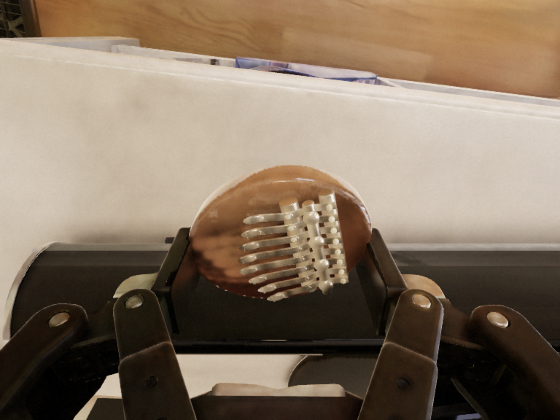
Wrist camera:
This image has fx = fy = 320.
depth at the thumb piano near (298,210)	105 millimeters.
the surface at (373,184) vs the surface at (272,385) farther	The surface at (272,385).
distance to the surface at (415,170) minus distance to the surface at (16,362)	160 millimeters.
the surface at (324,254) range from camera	112 millimeters.
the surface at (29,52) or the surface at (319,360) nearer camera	The surface at (29,52).
